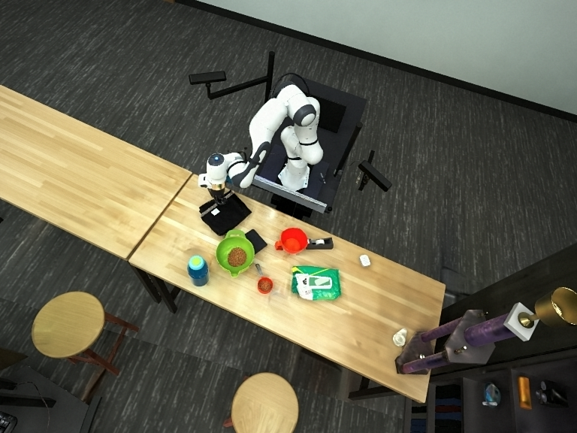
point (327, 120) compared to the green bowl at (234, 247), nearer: The green bowl at (234, 247).
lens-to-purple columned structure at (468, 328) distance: 1.23 metres.
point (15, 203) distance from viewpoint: 1.71 metres.
